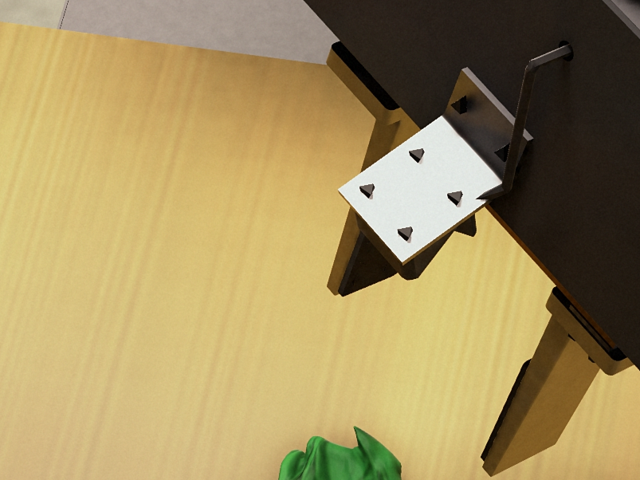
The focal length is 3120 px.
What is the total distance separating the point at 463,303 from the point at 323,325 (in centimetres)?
4.7

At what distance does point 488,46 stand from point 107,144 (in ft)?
1.033

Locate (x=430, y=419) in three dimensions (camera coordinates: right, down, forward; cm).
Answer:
(3.6, 5.8, 101.1)

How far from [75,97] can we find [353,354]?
14.4cm

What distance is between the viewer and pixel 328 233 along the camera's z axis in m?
1.052

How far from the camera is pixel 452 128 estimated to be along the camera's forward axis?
2.635 feet

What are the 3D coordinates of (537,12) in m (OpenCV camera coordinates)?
(0.053, -0.056, 0.765)

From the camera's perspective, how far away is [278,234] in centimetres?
105.3

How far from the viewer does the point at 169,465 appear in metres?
1.009

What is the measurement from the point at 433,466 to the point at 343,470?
0.110 ft

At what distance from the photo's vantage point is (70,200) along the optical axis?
3.497 ft

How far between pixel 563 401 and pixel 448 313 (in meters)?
0.182

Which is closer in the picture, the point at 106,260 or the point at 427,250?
the point at 427,250

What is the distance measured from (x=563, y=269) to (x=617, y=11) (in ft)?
0.260

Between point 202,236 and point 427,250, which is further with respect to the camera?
point 202,236

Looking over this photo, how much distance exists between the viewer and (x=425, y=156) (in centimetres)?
80.0

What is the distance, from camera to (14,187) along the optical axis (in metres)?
1.070

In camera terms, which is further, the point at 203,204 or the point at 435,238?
the point at 203,204

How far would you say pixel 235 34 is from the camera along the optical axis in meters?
1.605

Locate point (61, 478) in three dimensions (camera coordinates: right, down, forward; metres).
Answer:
(-0.084, 0.077, 1.009)

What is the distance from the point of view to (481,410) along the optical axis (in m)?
1.012

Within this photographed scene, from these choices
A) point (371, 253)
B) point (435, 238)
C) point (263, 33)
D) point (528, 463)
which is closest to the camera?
point (435, 238)

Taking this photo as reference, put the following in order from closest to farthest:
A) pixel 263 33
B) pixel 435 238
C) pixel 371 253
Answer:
1. pixel 435 238
2. pixel 371 253
3. pixel 263 33
